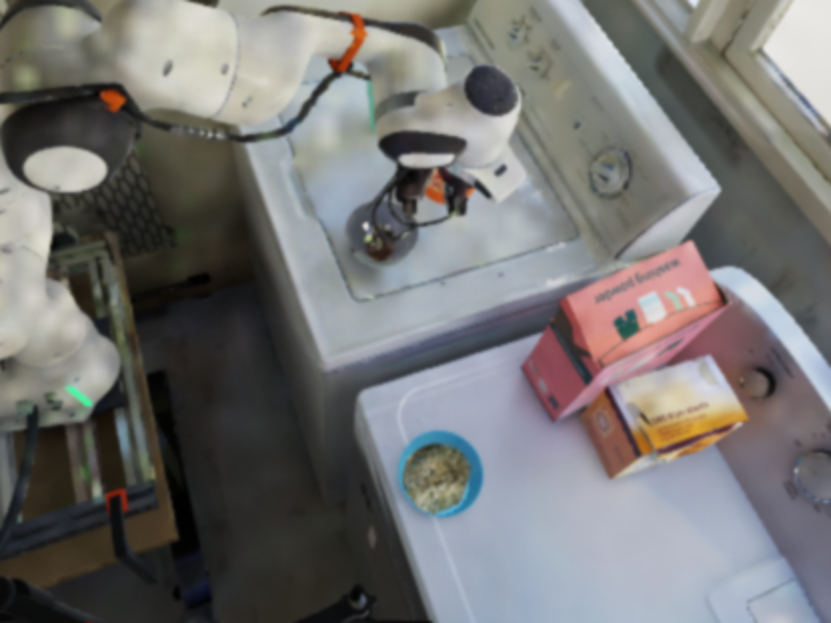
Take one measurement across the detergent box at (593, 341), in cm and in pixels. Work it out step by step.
Physical span: about 31.2 cm
Endpoints: (526, 377), (712, 280)
Span in the image = sqrt((712 - 526)^2 + (377 - 280)^2) = 210 px
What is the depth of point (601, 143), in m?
1.256
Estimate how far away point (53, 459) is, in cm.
113.4
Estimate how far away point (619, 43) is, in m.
1.588
